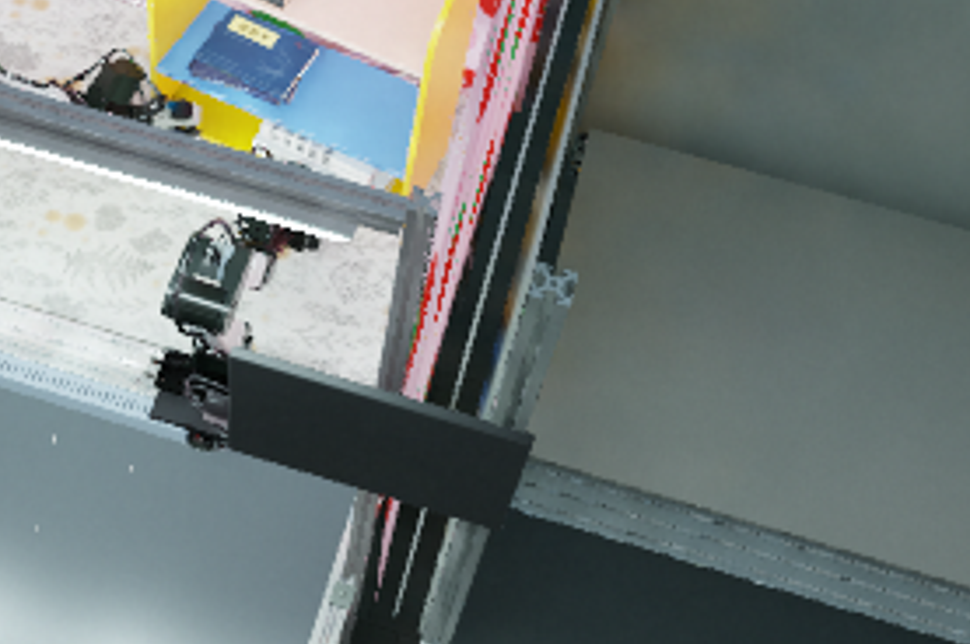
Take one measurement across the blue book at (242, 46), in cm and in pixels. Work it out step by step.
Real span ≈ 18.4 cm
Edges: (210, 31), (300, 74)
Apparent span = √((300 − 210)² + (74 − 31)²) = 100 px
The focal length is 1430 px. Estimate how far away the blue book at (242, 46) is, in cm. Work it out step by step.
Distance from the camera = focal length × real span / apparent span = 1430 × 18.4 / 100 = 263.1 cm
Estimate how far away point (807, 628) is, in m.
2.12
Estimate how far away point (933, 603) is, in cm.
216.4
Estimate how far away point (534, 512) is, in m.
2.20
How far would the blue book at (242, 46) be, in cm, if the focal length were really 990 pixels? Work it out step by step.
Distance from the camera = focal length × real span / apparent span = 990 × 18.4 / 100 = 182.2 cm
